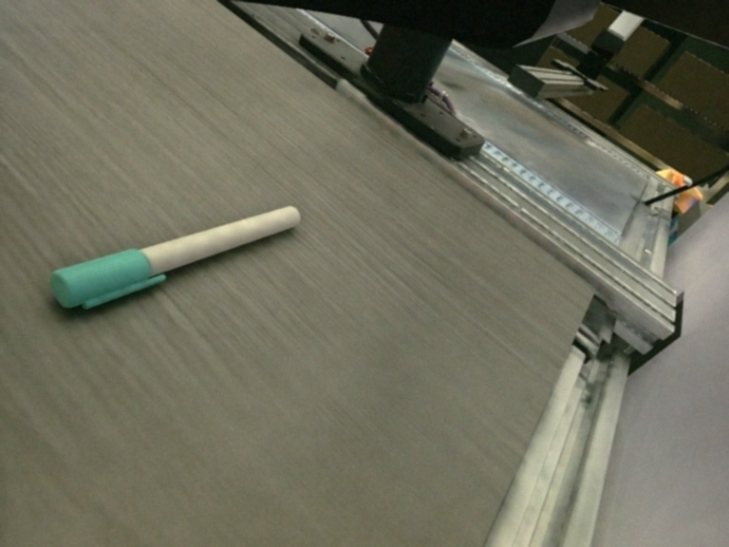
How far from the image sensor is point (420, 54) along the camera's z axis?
385 millimetres

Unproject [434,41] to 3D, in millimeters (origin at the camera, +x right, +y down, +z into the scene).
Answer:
(59, -196, 380)

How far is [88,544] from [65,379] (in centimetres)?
4.5

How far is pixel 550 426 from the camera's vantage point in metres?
0.217

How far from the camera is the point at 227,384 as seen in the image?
0.146 metres

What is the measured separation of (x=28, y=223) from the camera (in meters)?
0.157

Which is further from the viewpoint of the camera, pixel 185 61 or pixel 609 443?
pixel 185 61

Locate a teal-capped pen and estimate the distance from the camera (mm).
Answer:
[71,291], 134 mm

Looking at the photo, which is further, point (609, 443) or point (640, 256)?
point (640, 256)

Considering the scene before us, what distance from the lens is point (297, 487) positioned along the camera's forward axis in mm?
131

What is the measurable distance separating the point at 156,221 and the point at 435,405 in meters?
0.135

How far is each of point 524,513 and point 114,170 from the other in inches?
8.71

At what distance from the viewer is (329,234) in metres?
0.231

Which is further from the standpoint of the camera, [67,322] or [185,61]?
[185,61]

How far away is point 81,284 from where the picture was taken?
136mm

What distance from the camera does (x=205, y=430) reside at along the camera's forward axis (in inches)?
5.19

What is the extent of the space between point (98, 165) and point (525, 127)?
0.546m

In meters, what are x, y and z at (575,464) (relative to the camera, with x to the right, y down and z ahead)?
(0.118, 0.107, 0.251)
